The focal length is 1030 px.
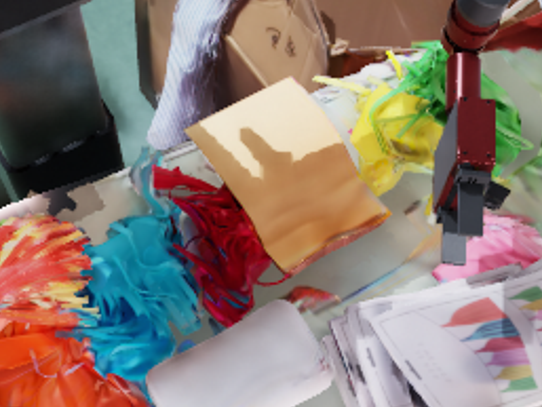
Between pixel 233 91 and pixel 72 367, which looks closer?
pixel 72 367

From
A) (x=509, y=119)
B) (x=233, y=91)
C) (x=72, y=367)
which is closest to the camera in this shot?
(x=72, y=367)

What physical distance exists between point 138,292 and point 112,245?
2.92 inches

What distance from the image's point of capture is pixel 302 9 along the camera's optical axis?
5.454 feet

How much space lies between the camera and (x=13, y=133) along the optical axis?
1.399 metres

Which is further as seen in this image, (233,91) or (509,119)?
(233,91)

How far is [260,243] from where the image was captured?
134.8 centimetres

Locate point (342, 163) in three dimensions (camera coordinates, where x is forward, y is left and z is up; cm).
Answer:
(140.5, -9.8, 5.4)

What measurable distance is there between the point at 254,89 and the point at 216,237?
0.542 metres

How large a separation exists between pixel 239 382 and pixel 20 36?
1.559 feet

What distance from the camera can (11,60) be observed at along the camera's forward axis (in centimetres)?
126.7

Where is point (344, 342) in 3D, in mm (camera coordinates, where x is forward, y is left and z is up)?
(1275, -92, -173)

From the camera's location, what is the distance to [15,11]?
117.3 cm

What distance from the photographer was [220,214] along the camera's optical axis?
1376 mm

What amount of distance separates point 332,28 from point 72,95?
0.626m

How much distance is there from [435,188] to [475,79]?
0.463 ft

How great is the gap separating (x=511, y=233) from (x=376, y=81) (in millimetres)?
300

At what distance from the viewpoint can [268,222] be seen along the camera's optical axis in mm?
1358

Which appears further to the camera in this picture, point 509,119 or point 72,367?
point 509,119

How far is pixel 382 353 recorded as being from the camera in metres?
1.233

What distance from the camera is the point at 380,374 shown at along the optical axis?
4.013 feet

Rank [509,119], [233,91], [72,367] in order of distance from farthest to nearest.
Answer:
[233,91] → [509,119] → [72,367]

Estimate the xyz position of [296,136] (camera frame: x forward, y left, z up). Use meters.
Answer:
(1.433, -0.036, 0.093)
